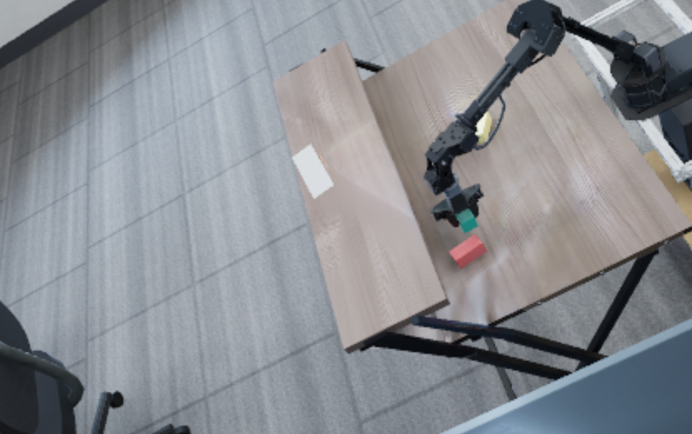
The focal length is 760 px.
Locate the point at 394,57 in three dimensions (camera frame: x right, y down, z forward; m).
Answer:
(0.195, -0.635, 3.093)

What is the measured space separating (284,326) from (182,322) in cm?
45.5

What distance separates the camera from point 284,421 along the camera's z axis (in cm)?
233.6

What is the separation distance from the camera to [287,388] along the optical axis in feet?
7.885

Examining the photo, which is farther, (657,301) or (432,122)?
(657,301)

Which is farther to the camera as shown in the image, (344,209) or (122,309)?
(122,309)

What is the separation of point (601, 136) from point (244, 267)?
1.626 meters

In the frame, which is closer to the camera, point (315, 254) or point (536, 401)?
point (536, 401)

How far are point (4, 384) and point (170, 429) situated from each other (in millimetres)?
617

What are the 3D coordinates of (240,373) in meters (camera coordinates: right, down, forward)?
(-0.348, 0.517, 2.530)

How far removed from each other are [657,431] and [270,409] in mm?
1344

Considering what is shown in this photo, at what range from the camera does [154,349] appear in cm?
278.6

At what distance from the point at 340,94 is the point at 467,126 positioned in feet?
1.628

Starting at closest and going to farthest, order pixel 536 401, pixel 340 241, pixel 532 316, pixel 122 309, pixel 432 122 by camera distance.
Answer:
pixel 536 401
pixel 340 241
pixel 432 122
pixel 532 316
pixel 122 309

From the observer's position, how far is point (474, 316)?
137.9 cm

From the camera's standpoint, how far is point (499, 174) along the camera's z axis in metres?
1.542

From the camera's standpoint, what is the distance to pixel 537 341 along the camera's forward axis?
1400 millimetres

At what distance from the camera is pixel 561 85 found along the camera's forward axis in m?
1.599

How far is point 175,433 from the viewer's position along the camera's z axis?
7.989 feet

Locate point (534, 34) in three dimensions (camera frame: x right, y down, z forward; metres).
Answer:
(0.311, -0.301, 1.266)

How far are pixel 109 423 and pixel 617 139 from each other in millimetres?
2022

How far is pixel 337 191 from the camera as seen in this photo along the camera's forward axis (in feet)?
5.069

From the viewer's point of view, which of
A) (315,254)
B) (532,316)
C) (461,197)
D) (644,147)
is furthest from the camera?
(315,254)
